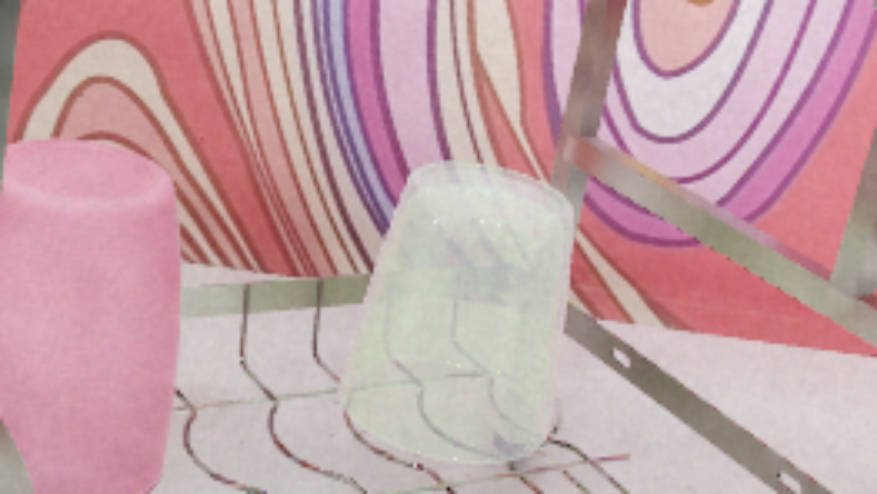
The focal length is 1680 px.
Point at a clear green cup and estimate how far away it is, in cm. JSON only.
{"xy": [461, 252], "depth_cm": 58.6}
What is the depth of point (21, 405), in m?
0.506
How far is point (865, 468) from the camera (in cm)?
79.4
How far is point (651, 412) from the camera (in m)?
0.806
